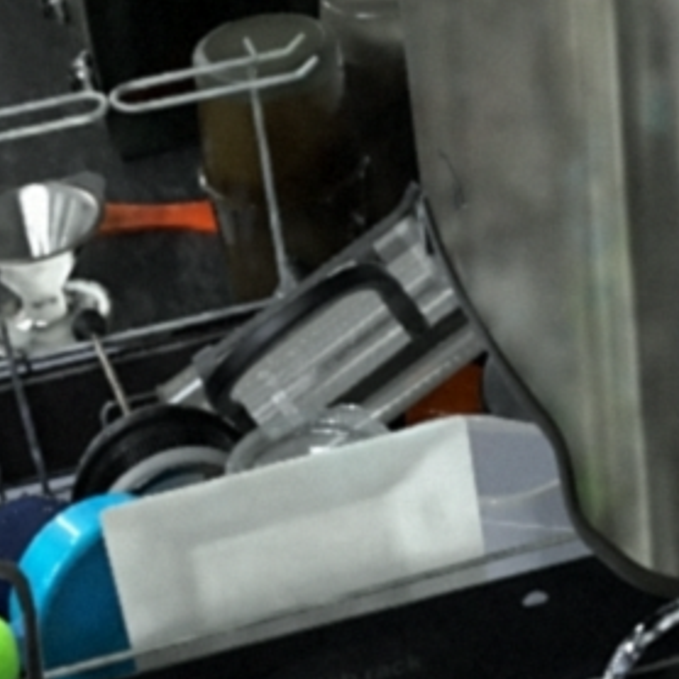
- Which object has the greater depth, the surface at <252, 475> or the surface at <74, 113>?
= surface at <74, 113>
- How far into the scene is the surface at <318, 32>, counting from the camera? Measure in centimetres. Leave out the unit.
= 164.1
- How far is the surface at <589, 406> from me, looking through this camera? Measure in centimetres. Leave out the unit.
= 94.9
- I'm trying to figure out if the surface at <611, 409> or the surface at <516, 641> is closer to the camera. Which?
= surface at <611, 409>
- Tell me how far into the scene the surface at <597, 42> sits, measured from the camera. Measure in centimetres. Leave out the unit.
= 83.7
